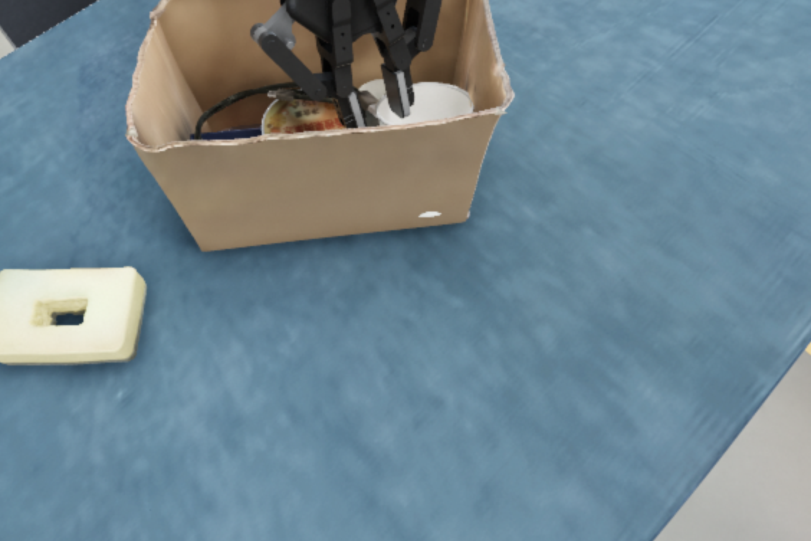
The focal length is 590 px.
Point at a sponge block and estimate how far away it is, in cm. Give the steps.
Position in the image: (49, 297)
Endpoints: (62, 269), (62, 365)
Size in the image = 365 − 269 = 96 px
Physical size ≈ 7.3 cm
Distance from the camera = focal length × physical size / size in the image = 590 × 7.3 / 96 = 44.9 cm
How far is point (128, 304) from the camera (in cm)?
44.8
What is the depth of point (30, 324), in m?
0.447
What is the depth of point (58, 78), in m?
0.616
